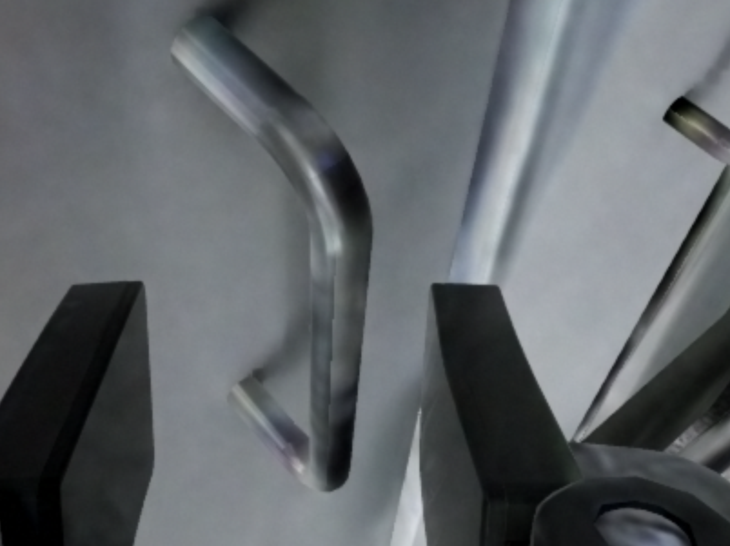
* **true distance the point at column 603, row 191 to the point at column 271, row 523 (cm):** 14.0
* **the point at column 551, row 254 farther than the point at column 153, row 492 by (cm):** 6.3
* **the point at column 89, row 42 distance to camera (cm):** 11.4
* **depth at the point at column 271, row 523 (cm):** 29.3
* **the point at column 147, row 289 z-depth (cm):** 15.9
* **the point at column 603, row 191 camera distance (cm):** 27.2
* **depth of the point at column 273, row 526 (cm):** 29.7
